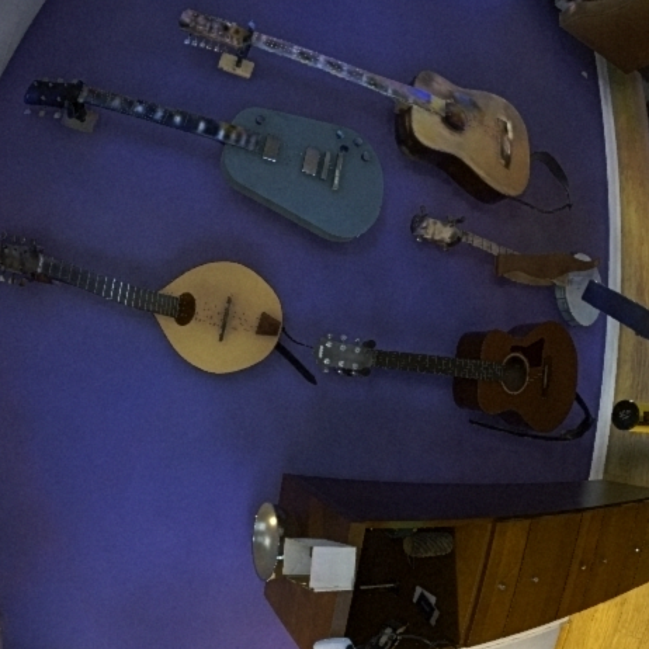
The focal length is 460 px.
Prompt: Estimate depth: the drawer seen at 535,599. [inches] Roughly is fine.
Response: 40

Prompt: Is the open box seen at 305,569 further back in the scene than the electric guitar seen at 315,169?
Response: nope

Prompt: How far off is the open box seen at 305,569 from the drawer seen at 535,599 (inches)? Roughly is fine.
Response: 26

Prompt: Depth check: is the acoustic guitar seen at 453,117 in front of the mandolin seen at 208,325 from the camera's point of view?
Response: nope

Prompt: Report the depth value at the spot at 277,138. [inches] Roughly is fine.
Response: 43

